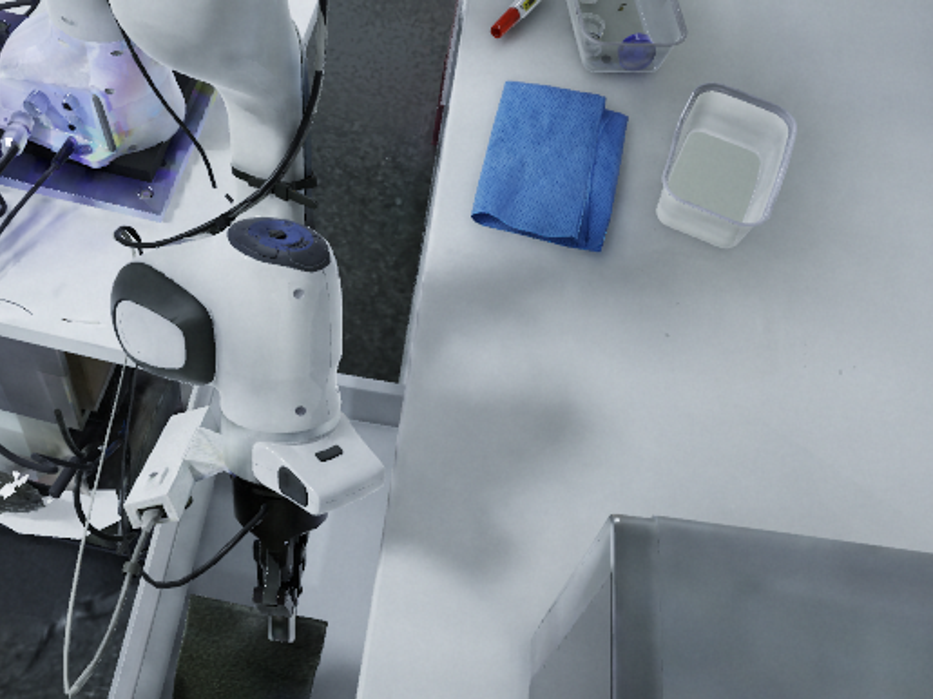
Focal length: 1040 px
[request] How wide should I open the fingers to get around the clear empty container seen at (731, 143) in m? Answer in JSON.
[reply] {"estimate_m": 0.112}
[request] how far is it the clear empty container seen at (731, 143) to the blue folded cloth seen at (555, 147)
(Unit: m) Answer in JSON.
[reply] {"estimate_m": 0.194}
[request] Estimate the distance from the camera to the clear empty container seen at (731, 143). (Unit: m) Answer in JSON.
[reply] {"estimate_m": 1.095}
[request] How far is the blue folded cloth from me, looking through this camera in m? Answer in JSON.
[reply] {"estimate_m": 1.061}
